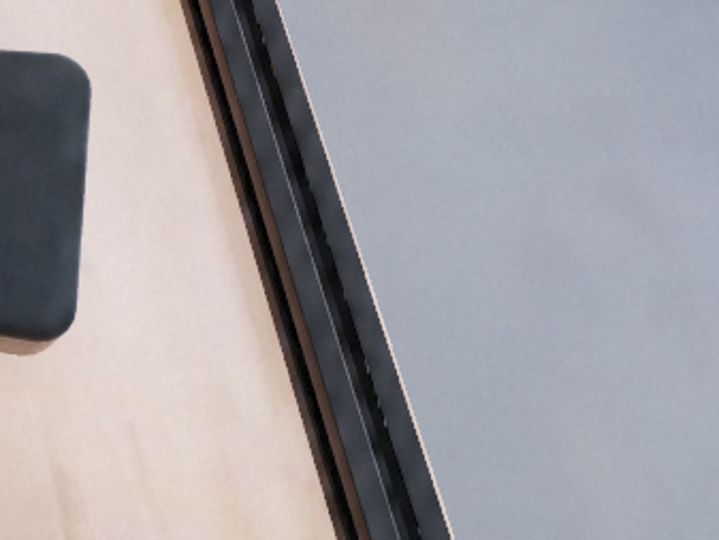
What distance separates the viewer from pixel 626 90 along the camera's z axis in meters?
2.005

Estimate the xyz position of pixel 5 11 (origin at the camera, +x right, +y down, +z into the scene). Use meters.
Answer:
(-0.096, -0.070, 0.632)

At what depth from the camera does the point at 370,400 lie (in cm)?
55.5

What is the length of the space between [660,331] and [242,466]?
4.261 feet

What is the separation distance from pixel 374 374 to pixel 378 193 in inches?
50.74

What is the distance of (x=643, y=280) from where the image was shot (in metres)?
1.855

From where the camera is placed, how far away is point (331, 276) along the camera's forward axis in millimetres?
579

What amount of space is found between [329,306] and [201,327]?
0.107 feet

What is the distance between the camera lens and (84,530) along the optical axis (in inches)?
20.75

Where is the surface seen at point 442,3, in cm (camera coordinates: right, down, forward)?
(7.3, -23.2, 201.6)

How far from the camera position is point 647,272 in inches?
73.35

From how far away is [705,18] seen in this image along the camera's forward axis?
2102 mm

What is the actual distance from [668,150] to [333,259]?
1.422m

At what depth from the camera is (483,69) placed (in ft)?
6.473

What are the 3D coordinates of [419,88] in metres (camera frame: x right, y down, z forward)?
(0.050, -0.151, 1.935)

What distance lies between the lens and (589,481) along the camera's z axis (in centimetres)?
170.0
